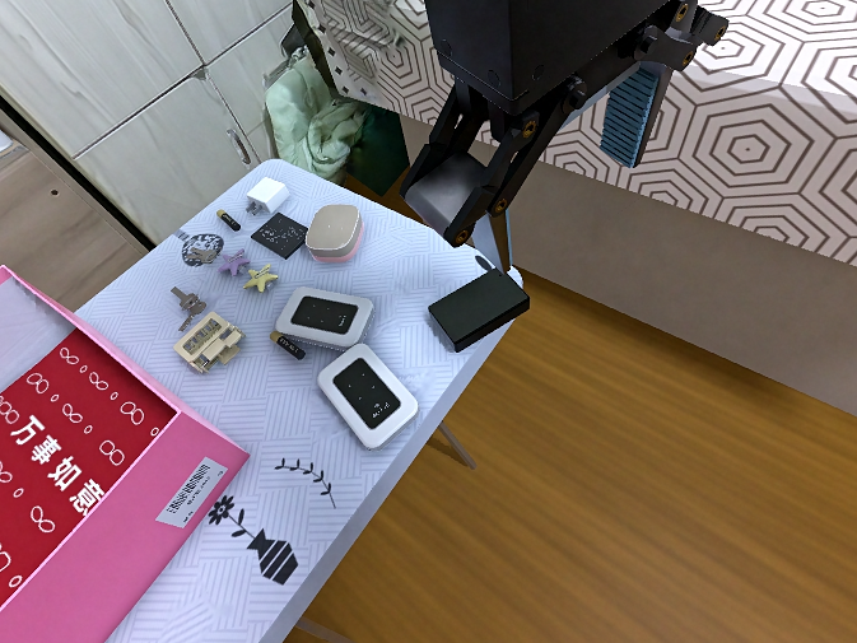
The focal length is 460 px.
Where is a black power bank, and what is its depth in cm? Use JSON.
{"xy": [473, 299], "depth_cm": 43.7}
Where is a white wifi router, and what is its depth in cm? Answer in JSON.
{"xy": [372, 419], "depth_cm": 38.7}
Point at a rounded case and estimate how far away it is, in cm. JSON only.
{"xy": [335, 228], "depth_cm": 51.0}
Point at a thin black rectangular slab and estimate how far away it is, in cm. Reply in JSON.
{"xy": [278, 238], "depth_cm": 54.6}
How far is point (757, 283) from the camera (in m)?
0.877
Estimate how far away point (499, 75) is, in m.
0.135
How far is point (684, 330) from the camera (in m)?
1.095
